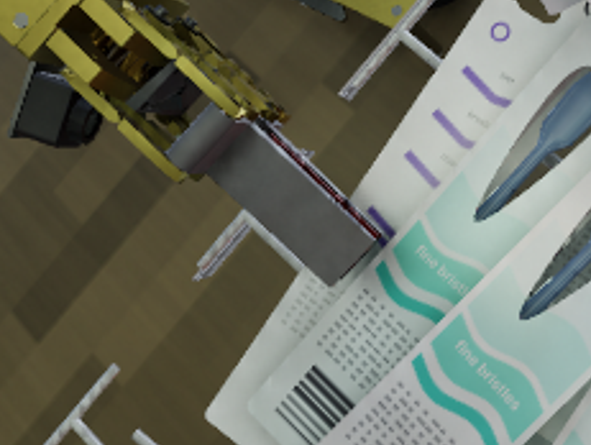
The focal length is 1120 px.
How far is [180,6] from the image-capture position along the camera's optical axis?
447mm

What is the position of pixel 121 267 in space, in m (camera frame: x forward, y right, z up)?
(1.631, -0.245, -0.062)

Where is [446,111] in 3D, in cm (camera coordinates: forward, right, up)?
(44.1, 6.0, 4.4)

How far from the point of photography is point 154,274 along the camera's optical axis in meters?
1.605

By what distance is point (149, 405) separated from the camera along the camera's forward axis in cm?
157.3

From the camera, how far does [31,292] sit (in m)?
1.688

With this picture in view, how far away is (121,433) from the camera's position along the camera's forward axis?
1584 millimetres

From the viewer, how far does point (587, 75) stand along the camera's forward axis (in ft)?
1.366

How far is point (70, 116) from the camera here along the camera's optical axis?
0.413 m

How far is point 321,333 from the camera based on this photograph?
43.7 centimetres

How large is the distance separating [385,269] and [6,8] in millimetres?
166

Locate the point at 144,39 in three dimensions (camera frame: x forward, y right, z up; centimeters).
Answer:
(37.4, -5.0, 6.1)

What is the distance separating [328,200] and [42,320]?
4.412 ft

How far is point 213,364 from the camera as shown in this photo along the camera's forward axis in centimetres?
154.2
